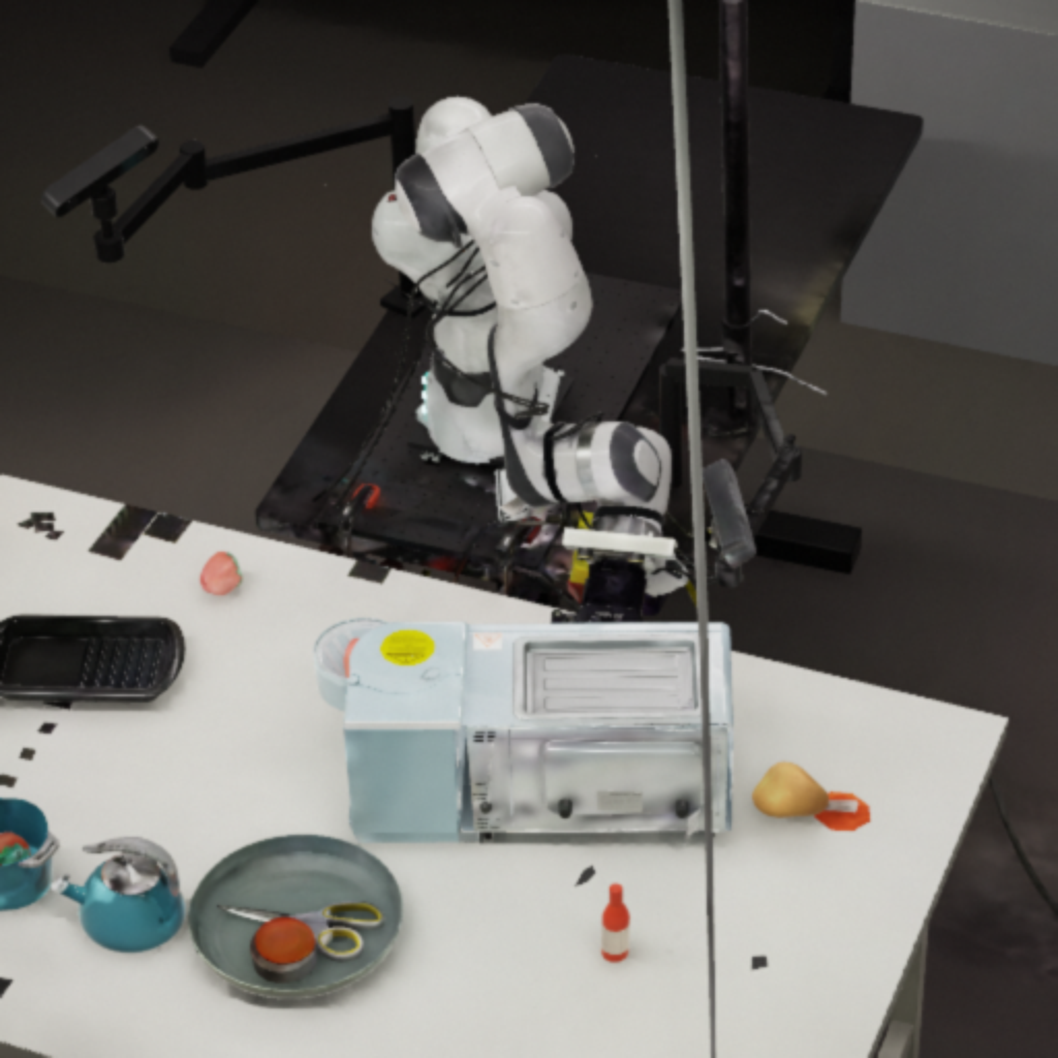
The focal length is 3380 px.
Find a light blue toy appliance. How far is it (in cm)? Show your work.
Location: (422, 693)
Endpoints: (509, 624), (509, 832)
Size in the image = 832 - 624 = 208 px
Real size: about 24.8 cm
Depth = focal length * real size / size in the image = 3380 * 24.8 / 208 = 403.0 cm
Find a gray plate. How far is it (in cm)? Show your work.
Location: (261, 868)
Endpoints: (188, 916), (402, 916)
Size in the image = 402 - 188 = 214 px
Real size: about 24.9 cm
Depth = focal length * real size / size in the image = 3380 * 24.9 / 214 = 393.3 cm
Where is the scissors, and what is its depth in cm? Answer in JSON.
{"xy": [315, 918], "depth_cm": 393.2}
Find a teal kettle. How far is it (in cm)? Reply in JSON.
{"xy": [149, 916], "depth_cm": 389.7}
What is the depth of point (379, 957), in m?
3.856
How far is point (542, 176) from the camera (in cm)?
399.3
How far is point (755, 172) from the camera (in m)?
5.096
